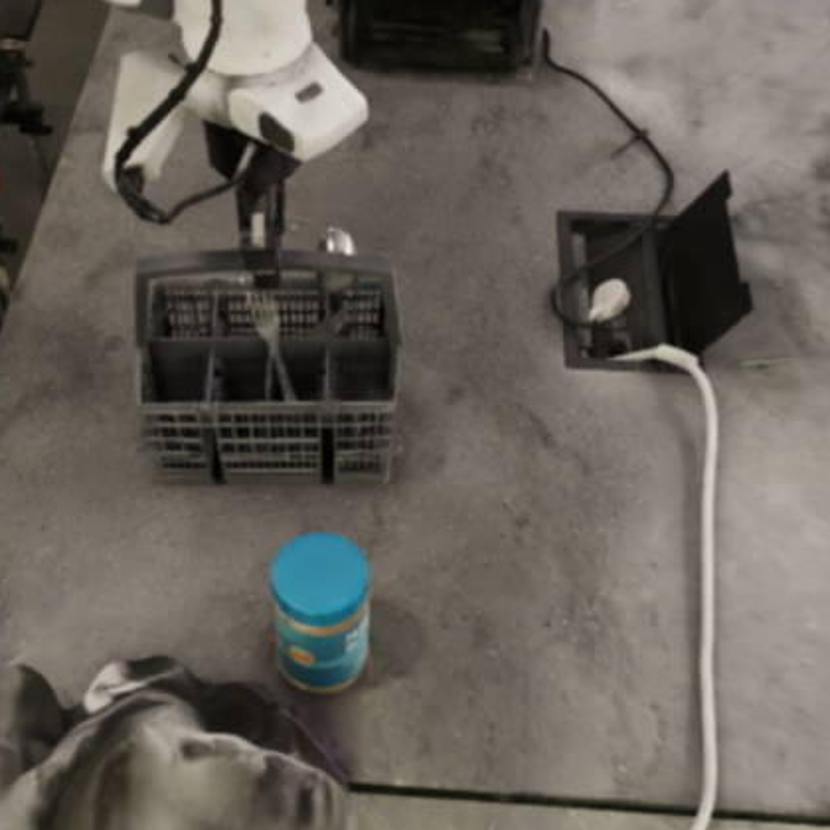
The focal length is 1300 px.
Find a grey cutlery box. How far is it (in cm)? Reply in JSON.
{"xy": [236, 384], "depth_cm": 116.6}
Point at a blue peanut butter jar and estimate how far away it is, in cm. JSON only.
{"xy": [301, 647], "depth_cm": 98.0}
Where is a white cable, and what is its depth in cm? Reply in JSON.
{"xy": [706, 668], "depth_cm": 104.3}
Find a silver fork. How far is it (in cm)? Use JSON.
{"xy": [267, 331], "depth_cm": 111.0}
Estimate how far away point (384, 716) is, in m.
1.025
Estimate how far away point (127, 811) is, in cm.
89.8
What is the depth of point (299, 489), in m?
1.167
